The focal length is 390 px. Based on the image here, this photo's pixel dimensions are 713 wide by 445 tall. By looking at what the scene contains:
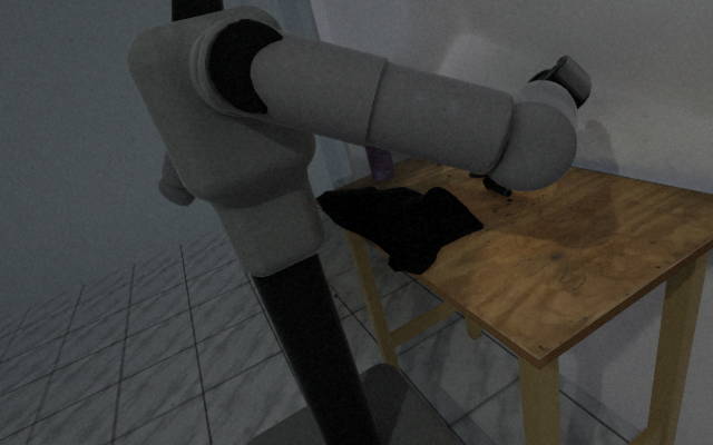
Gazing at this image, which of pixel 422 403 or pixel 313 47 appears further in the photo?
pixel 422 403

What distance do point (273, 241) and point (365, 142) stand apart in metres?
0.28

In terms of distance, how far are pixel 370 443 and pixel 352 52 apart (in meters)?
0.87

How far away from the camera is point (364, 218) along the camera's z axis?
0.92 metres

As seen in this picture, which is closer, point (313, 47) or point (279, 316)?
point (313, 47)

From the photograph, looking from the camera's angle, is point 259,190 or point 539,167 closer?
point 539,167

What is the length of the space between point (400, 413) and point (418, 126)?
94.3cm

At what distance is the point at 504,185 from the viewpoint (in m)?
0.39

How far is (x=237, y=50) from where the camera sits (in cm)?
34.8

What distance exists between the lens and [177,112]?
0.47 m

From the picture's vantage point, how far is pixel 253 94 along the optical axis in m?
0.36

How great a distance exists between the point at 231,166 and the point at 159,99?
0.11 meters

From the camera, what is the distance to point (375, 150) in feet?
3.57

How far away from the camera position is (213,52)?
342 millimetres

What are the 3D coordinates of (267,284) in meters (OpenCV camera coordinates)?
(-0.155, 0.108, 0.679)

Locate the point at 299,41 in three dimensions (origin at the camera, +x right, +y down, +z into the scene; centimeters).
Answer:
(-5.4, -17.0, 36.4)

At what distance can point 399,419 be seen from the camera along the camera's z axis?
3.453ft

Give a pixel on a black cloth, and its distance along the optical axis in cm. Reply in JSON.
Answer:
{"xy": [380, 221], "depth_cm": 88.8}
